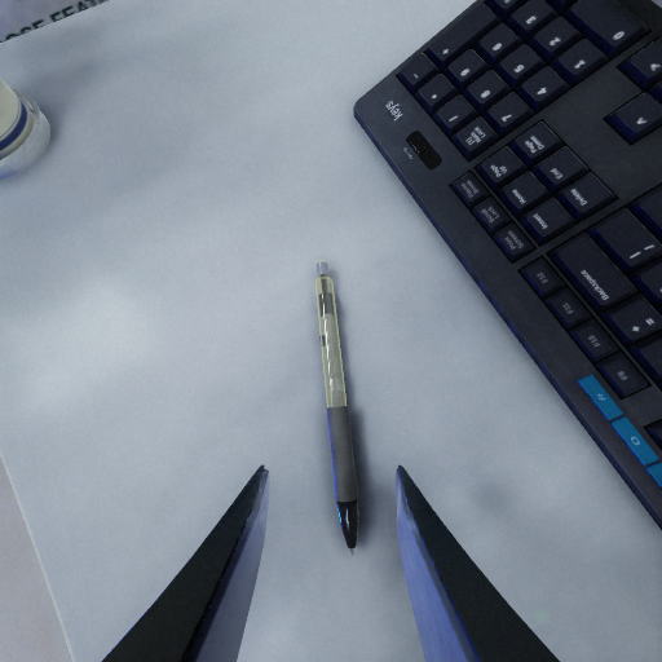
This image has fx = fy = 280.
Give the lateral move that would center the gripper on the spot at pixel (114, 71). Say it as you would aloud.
Fifteen centimetres left.
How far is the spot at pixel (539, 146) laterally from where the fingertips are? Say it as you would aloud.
Eleven centimetres right.
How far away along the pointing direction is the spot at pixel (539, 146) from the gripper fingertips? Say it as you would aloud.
Eleven centimetres.
